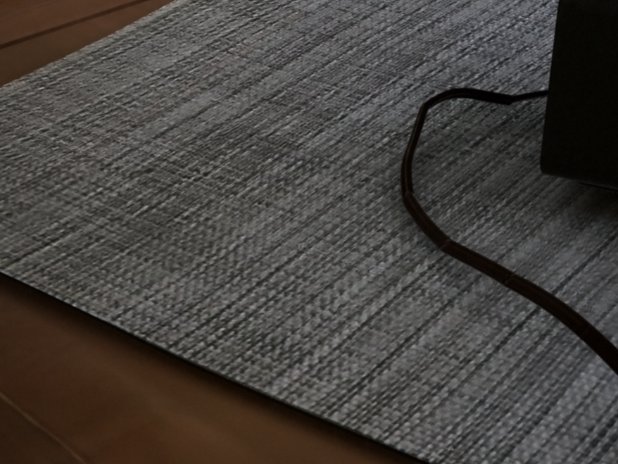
In the actual world, the power cord seen at <538, 296> is how far from point <451, 456>? In millimeters, please. 45 millimeters
Measure how far point <12, 238> and point <84, 100> are from each other. In millimeters, please. 88 millimeters
distance from camera to the power cord seen at <538, 296>? In millimeters, please. 344 millimeters
